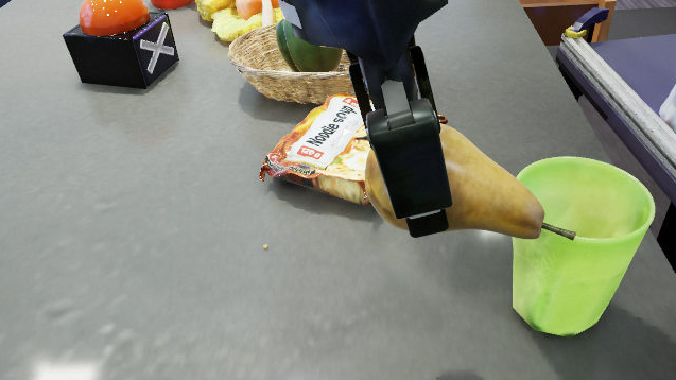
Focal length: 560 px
Question: How much is the distance from the black box at 149,47 to the pear at 489,200?
Answer: 0.601 metres.

Question: How much is the distance from pixel 235,375 to pixel 55,59?
Answer: 0.673 metres.

Question: For this image, is the camera closer to the pear at 489,200 or not, when compared with the black box at 149,47?
Answer: Yes.

Question: What's the distance from my viewpoint to pixel 24,183?
Answer: 0.613 metres.

Question: Depth ordering question: pixel 489,144 in front of pixel 142,27 relative to the camera?
Answer: Yes.

Question: Out of pixel 55,59 and pixel 394,311, which one is the farther away?
Answer: Pixel 55,59.

